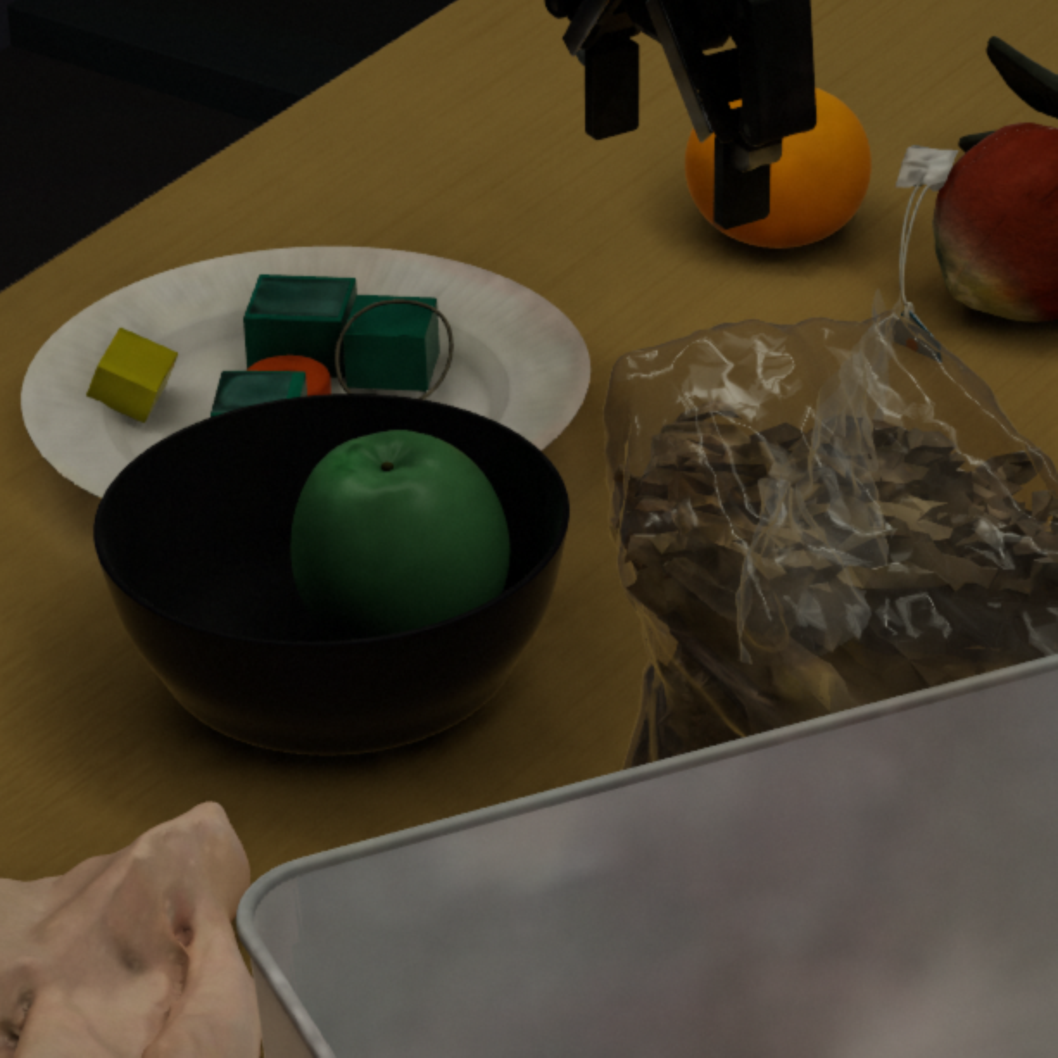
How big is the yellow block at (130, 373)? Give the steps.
Actual span ~ 2.7 cm
Opposite edges: (101, 359), (163, 390)
Span in pixels = sqrt((163 - 101)**2 + (390 - 359)**2) = 69 px
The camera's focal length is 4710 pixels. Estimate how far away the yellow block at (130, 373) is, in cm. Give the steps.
Distance = focal length * actual span / span in pixels = 4710 * 2.7 / 69 = 184.3 cm
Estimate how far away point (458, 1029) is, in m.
1.39
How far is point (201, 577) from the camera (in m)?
1.75
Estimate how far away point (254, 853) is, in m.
1.63
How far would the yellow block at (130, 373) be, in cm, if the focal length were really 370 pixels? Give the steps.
Distance = focal length * actual span / span in pixels = 370 * 2.7 / 69 = 14.5 cm
